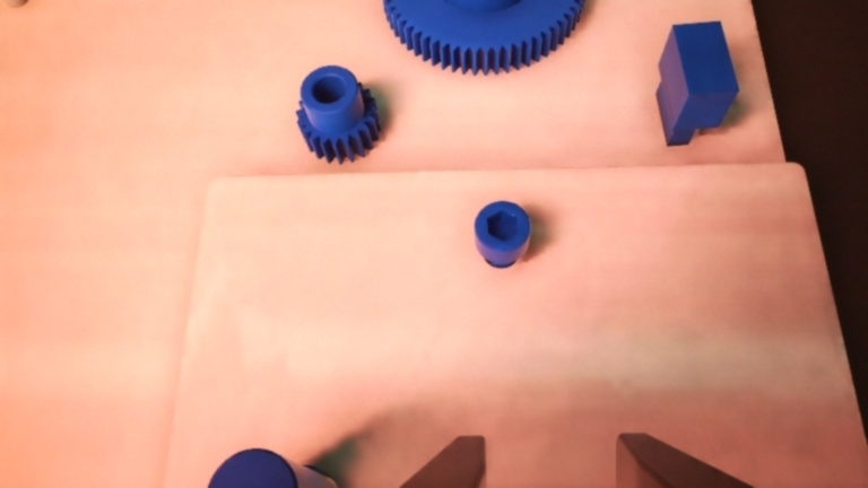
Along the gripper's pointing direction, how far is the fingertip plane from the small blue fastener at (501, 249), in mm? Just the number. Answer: 55
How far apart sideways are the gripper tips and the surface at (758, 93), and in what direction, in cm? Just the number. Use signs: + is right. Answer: 6.8
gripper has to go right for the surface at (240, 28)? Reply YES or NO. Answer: NO.
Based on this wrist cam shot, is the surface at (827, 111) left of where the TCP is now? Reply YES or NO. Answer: NO.
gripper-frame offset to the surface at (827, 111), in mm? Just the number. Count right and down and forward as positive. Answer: [90, -52, 115]
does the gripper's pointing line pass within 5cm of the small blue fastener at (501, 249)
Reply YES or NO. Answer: YES.
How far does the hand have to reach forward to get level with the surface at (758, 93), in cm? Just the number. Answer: 11.1
